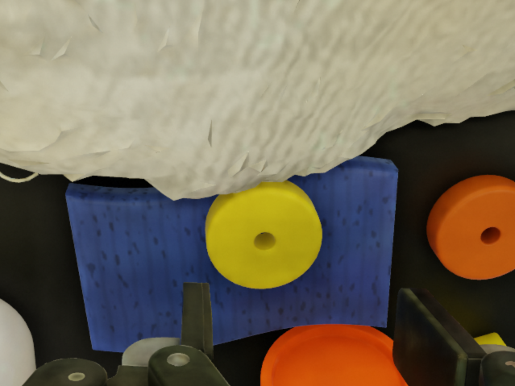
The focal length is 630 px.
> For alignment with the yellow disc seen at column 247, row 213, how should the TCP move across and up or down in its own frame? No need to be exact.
left by 1 centimeter, up by 2 centimeters
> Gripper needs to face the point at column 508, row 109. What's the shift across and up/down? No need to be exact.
right by 7 centimeters, up by 5 centimeters
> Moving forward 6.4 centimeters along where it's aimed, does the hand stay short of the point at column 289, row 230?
no
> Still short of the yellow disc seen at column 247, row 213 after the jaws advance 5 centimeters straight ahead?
no
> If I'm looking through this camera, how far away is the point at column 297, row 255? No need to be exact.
20 centimeters
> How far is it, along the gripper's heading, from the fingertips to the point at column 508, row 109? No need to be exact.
4 centimeters
